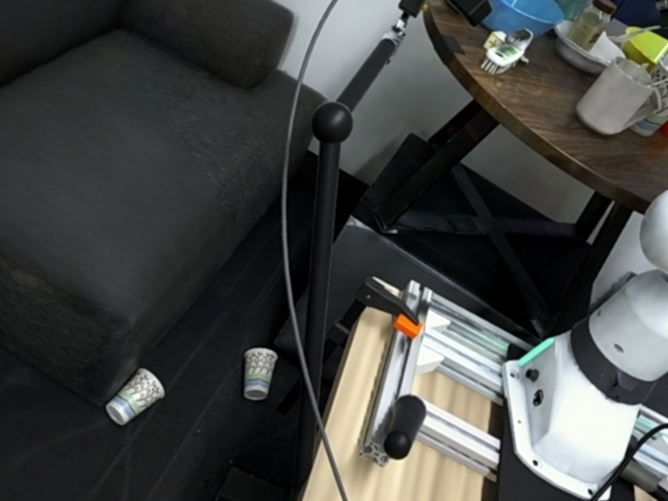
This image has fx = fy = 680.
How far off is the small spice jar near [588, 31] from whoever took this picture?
I'd say 1.3 meters.
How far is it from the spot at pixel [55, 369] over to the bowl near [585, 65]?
About 1.3 meters apart.
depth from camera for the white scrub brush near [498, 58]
That's 1.1 meters.
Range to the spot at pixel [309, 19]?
Looks like 2.1 meters.
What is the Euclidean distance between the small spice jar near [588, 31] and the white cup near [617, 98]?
About 0.3 meters apart.
